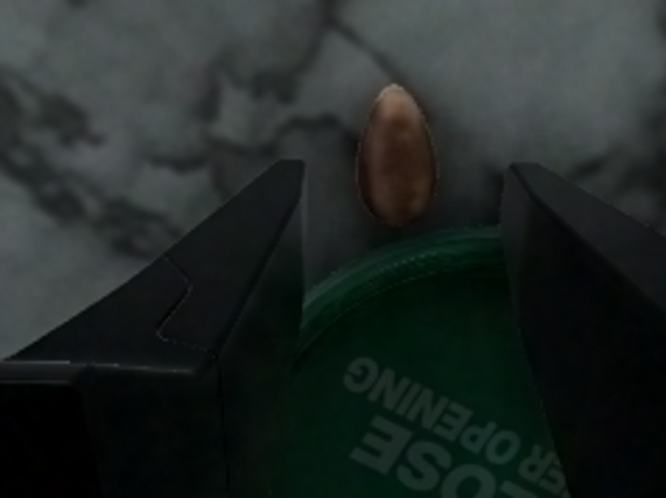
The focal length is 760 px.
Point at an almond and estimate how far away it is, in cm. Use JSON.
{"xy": [387, 155], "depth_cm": 11.7}
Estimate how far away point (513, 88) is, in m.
0.121
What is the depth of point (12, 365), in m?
0.037
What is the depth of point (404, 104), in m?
0.117
